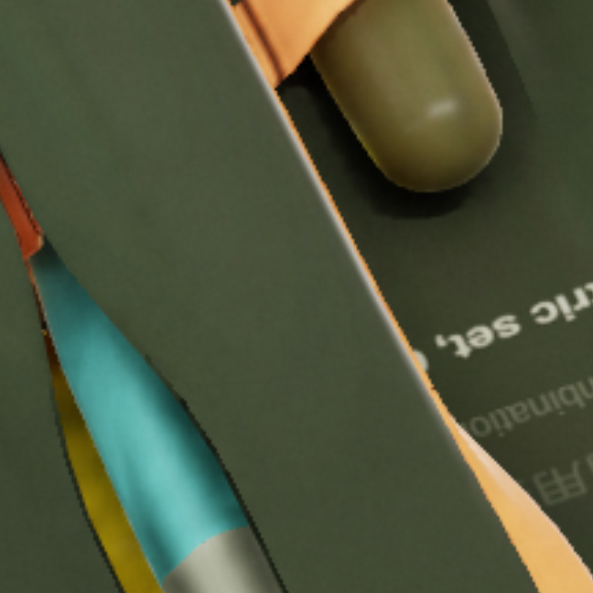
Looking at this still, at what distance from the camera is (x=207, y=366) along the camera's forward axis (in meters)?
0.534

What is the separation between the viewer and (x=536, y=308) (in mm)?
595

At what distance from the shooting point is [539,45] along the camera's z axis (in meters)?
0.611

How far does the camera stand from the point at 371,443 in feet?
1.788

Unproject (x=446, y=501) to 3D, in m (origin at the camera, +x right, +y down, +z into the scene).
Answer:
(0.015, 0.020, 0.548)

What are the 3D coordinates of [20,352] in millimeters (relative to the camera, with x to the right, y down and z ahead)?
(-27, 5, 536)

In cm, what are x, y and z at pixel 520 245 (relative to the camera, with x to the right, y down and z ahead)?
(2.4, -0.5, 59.9)

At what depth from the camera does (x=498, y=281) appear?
1.957ft

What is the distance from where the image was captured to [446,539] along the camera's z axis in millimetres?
544

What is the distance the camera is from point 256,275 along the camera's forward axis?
0.550 m

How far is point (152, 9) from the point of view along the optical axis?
0.568 m

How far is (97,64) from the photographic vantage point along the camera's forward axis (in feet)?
1.817
